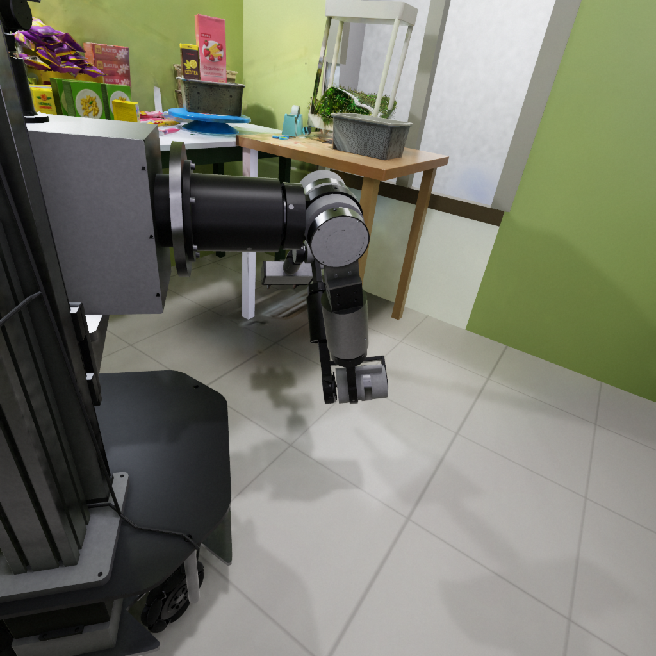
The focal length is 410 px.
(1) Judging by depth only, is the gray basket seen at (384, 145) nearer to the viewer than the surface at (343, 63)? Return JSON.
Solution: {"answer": true}
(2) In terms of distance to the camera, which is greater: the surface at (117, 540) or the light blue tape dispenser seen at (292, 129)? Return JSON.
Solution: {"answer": "light blue tape dispenser seen at (292, 129)"}
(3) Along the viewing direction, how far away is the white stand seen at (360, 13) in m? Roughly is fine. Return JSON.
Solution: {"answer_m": 1.5}
